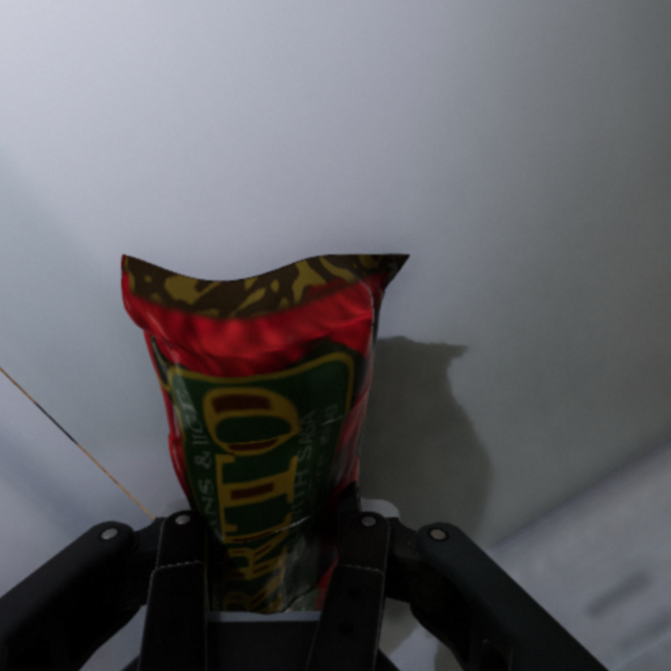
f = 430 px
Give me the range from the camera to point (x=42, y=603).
9.1 cm
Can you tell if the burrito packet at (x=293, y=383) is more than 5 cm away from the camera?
yes
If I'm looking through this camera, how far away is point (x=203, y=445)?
11.6 cm
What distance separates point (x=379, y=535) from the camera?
11.6 cm
